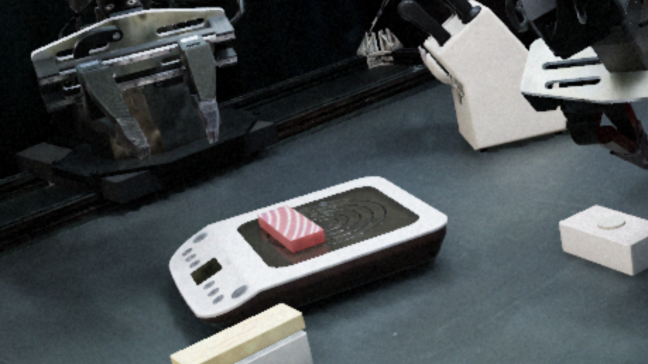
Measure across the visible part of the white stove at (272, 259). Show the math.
Actual size ~ 18.8 cm
Edges: (178, 289), (436, 209)
Size in the image = sqrt((436 - 178)**2 + (289 - 209)**2) = 270 px
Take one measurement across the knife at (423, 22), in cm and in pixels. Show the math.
Actual size ~ 5.6 cm
Edges: (401, 2), (446, 43)
Size in the image = sqrt((446 - 401)**2 + (43 - 2)**2) = 61 px
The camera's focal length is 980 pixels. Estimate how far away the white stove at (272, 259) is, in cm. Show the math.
Distance = focal length * actual size / size in the image = 980 * 18.8 / 270 = 68.2 cm
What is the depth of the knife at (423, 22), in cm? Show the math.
Distance = focal length * actual size / size in the image = 980 * 5.6 / 61 = 90.0 cm
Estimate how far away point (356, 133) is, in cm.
107.3
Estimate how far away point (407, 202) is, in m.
0.732
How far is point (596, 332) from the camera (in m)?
0.568
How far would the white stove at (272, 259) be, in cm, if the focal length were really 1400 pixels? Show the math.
Distance = focal length * actual size / size in the image = 1400 * 18.8 / 270 = 97.5 cm
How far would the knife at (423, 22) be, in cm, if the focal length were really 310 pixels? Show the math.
Distance = focal length * actual size / size in the image = 310 * 5.6 / 61 = 28.5 cm
